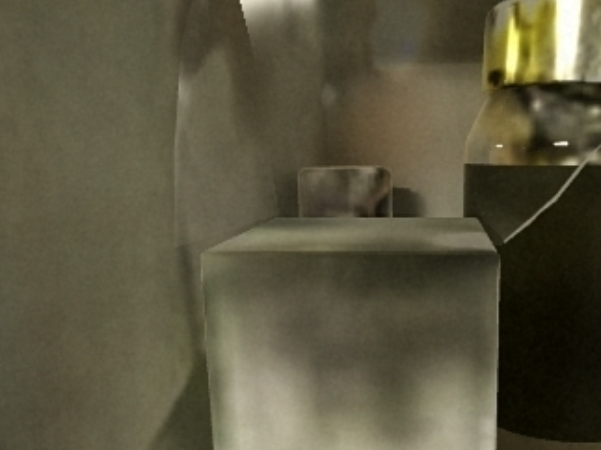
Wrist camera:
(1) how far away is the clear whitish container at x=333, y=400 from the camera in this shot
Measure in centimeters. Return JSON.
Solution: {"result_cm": 8.0}
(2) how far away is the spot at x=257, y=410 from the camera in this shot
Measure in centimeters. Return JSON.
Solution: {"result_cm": 8.2}
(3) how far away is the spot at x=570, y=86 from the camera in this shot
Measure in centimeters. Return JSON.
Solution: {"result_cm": 18.6}
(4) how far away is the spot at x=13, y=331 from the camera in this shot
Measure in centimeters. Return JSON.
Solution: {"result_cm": 14.4}
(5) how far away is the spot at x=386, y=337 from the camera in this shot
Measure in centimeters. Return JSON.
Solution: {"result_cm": 7.7}
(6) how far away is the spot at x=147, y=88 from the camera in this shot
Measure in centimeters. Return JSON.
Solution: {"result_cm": 19.0}
